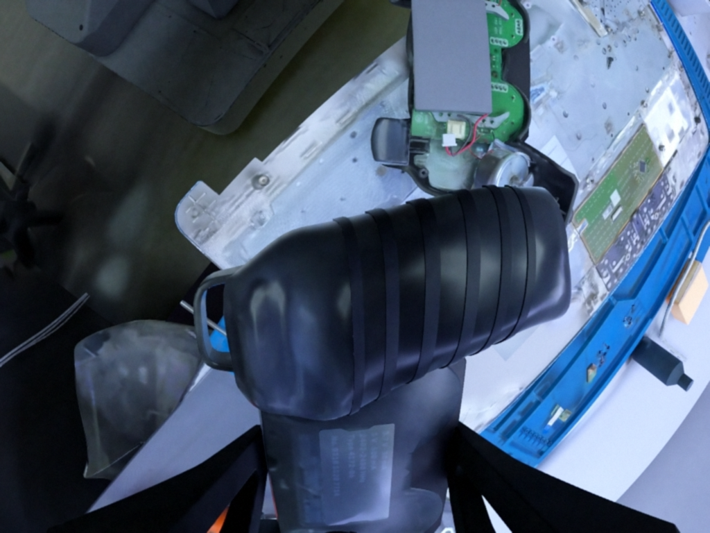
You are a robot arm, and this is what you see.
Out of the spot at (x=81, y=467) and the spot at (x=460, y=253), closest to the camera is the spot at (x=460, y=253).
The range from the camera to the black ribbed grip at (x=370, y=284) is 72 mm.
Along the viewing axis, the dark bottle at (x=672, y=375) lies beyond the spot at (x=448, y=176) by 54 mm.
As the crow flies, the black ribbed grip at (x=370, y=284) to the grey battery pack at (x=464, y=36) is 132 mm.
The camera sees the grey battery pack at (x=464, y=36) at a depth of 135 mm.
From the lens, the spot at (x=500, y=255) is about 69 mm away.
